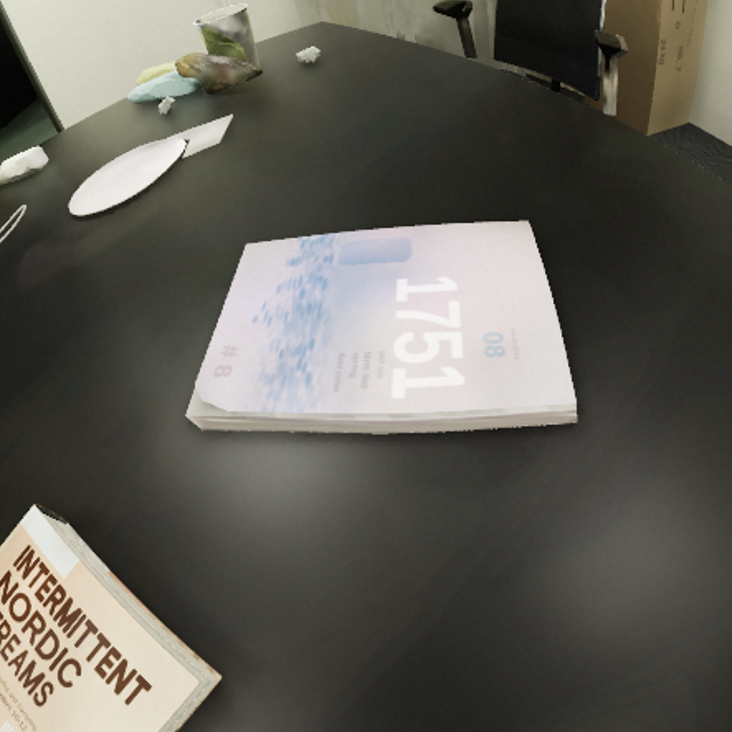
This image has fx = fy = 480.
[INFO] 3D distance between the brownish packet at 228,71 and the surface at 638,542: 95.8 cm
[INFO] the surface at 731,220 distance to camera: 43.3 cm
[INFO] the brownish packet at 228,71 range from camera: 77.6 cm
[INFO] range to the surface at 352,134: 61.8 cm
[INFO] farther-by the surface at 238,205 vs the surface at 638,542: 27.8 cm
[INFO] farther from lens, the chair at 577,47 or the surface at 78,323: the chair at 577,47
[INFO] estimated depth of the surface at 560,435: 32.3 cm
